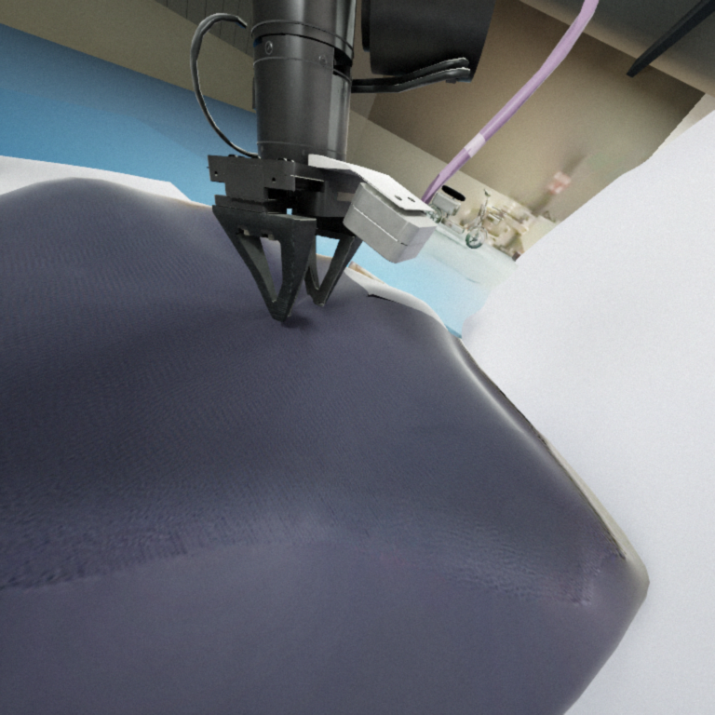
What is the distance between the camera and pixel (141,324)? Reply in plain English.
It's roughly 18.5 centimeters from the lens.
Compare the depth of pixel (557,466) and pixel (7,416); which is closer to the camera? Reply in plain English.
Pixel (7,416), by the look of it.
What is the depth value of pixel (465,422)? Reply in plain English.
It's 25.6 centimeters away.
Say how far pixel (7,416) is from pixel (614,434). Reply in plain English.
It comes to 43.9 centimeters.
